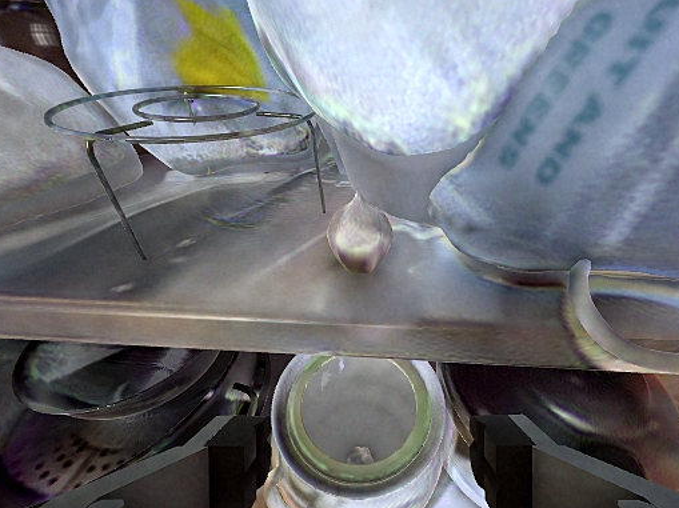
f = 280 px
far object the wire trivet at pixel (x=195, y=119) vs the garlic bulb at pixel (x=355, y=247) - The wire trivet.
depth to the surface at (x=538, y=214) - 12.8 centimetres.
the wire trivet at pixel (x=195, y=119) / the garlic bulb at pixel (x=355, y=247) distance - 12.0 centimetres.
